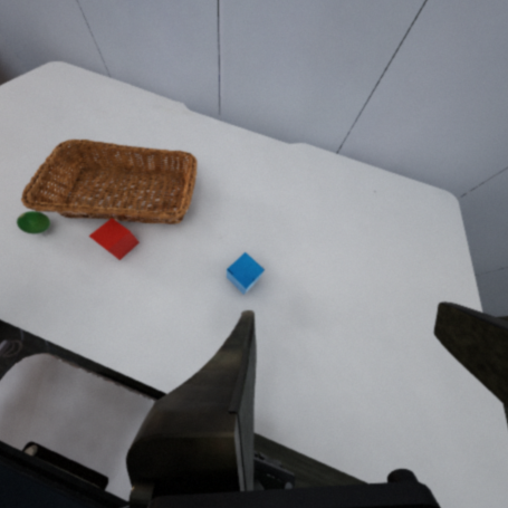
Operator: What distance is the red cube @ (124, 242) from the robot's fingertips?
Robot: Looks like 0.396 meters.
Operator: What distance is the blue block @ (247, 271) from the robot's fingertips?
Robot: Looks like 0.257 meters.
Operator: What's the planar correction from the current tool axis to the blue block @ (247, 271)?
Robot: To center the blue block @ (247, 271) on the tool axis, the gripper moves 0.069 meters to the left and 0.070 meters down.
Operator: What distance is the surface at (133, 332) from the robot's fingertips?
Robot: Looks like 0.360 meters.
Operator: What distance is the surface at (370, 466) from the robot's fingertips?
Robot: Looks like 0.365 meters.
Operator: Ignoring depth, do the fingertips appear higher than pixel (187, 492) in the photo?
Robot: Yes.
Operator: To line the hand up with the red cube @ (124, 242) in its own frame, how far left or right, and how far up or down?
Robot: You'd move 0.303 meters to the left and 0.022 meters down.
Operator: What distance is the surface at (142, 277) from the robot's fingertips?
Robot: Looks like 0.379 meters.
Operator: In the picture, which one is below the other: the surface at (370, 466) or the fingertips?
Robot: The surface at (370, 466) appears below the fingertips in the picture.
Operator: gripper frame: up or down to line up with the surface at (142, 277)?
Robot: In gripper coordinates, the vertical direction toward the surface at (142, 277) is down.
